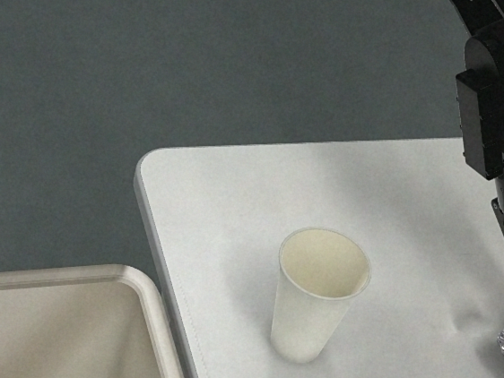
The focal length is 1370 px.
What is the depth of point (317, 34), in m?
2.659
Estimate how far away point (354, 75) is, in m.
2.613
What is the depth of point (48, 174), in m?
2.266
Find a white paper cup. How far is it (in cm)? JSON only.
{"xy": [305, 294], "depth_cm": 110.9}
